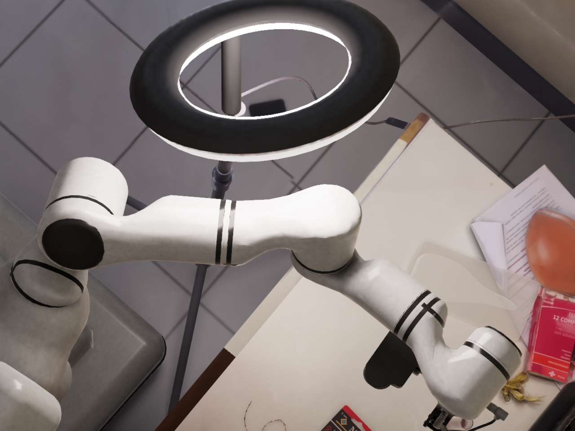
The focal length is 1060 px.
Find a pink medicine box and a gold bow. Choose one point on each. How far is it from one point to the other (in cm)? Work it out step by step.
Pink medicine box: pixel (555, 355), depth ≈ 155.8 cm
Gold bow: pixel (507, 387), depth ≈ 155.0 cm
Gap in the image plane ≈ 8.5 cm
Depth gap = 155.8 - 155.0 = 0.8 cm
Straight-line distance = √(gap in the image plane² + depth gap²) = √(8.5² + 0.8²) = 8.5 cm
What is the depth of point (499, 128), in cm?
262.6
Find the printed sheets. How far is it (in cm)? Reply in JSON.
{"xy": [506, 240], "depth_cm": 160.2}
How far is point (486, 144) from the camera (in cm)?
261.5
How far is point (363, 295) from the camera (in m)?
1.08
